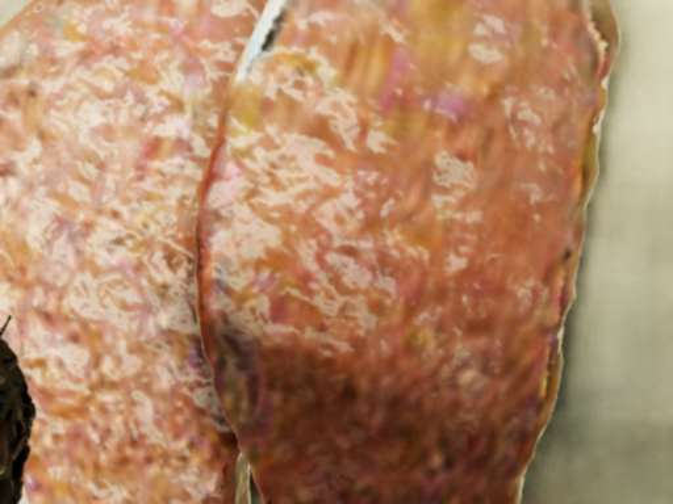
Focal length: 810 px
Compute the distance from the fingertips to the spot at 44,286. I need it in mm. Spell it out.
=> Seventy-six millimetres.
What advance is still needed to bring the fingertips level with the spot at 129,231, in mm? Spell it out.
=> Fifty-one millimetres.
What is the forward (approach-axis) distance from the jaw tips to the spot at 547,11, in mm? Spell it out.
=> Fifty-three millimetres.
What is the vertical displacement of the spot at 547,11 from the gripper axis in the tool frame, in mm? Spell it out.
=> Up: twenty-nine millimetres.
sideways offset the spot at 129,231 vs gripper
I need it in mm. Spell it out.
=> Left: thirty-nine millimetres.
